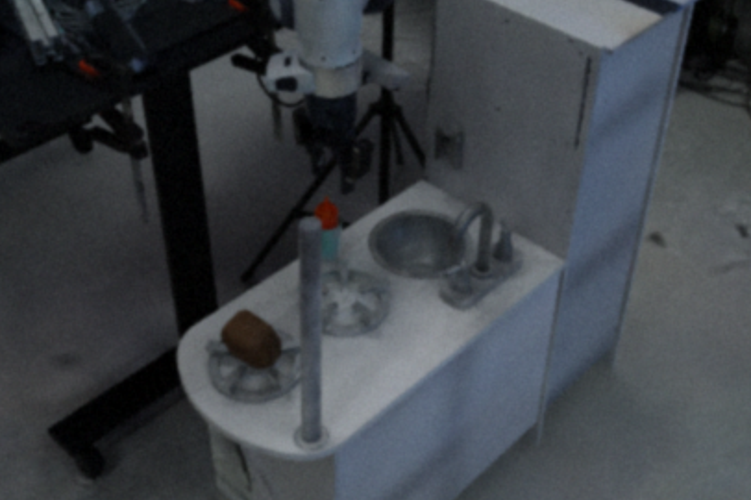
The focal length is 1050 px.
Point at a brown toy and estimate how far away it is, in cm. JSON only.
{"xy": [245, 345], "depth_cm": 135.9}
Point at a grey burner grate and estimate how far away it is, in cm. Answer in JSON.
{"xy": [341, 299], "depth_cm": 153.4}
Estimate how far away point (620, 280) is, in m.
1.89
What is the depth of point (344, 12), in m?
1.33
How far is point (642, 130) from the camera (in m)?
1.66
